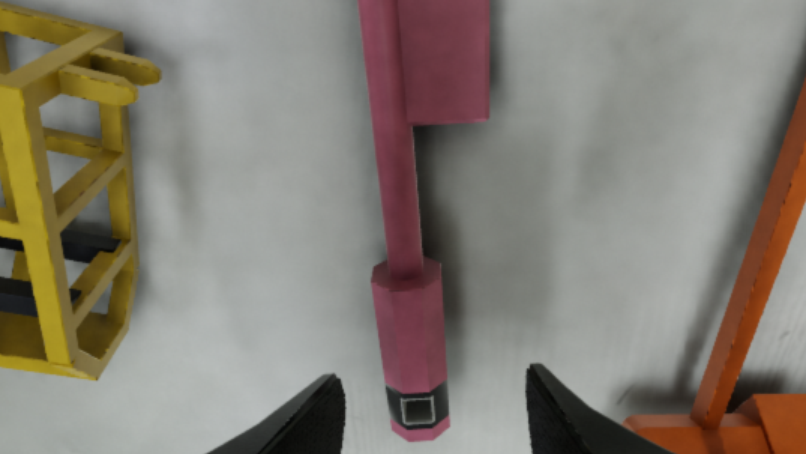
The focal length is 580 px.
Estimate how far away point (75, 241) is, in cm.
15.4
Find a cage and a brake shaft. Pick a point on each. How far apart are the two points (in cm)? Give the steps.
Cage: at (18, 338), depth ≈ 15.4 cm
Brake shaft: at (440, 81), depth ≈ 13.4 cm
Offset in the image plane ≈ 12.8 cm
Depth offset = 15.4 - 13.4 = 2.0 cm
Straight-line distance = √(offset in the image plane² + depth offset²) = √(12.8² + 2.0²) = 13.0 cm
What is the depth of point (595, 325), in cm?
19.6
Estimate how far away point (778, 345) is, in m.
0.205
